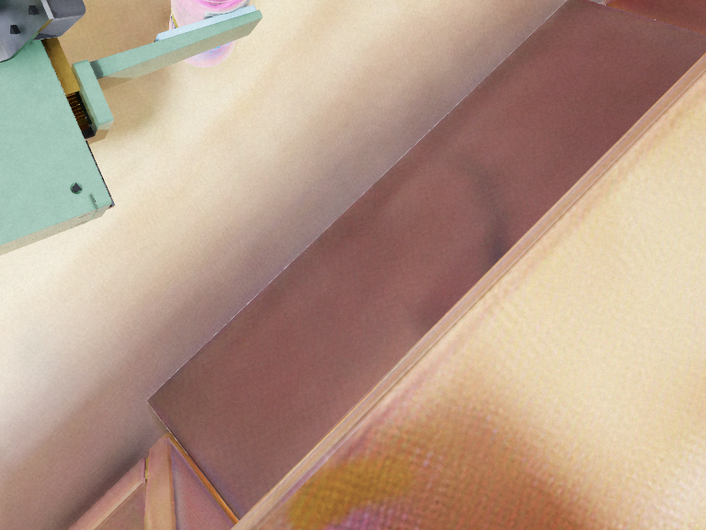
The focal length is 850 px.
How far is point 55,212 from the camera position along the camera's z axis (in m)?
0.322

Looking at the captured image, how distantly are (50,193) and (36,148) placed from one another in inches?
0.70

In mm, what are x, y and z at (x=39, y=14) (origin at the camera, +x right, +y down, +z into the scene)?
(-110, -88, 297)

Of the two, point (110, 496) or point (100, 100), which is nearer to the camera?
point (100, 100)

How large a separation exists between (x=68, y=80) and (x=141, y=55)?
0.033 metres

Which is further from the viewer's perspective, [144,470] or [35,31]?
[144,470]

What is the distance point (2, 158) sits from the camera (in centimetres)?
31.6

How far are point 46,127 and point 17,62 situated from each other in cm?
2.7

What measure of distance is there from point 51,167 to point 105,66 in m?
0.050

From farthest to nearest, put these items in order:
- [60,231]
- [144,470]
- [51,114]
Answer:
[144,470] > [60,231] > [51,114]

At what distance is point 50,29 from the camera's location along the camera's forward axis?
0.315 metres

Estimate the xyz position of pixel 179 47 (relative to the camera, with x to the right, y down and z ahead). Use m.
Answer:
(-0.072, -0.091, 0.354)

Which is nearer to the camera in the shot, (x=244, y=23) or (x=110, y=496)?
(x=244, y=23)

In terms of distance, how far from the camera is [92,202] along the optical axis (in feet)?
1.073

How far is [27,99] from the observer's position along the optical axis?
32.1cm

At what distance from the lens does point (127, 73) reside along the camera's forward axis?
0.354 meters

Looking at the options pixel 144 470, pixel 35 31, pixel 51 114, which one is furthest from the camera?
pixel 144 470

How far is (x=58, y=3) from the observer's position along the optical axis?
0.300m

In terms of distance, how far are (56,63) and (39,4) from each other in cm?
3.8

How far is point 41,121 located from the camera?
0.322m

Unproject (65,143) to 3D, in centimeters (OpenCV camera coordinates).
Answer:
(-11.0, -4.7, 32.5)

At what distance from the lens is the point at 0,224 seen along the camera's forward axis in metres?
0.314

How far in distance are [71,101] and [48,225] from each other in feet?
0.187
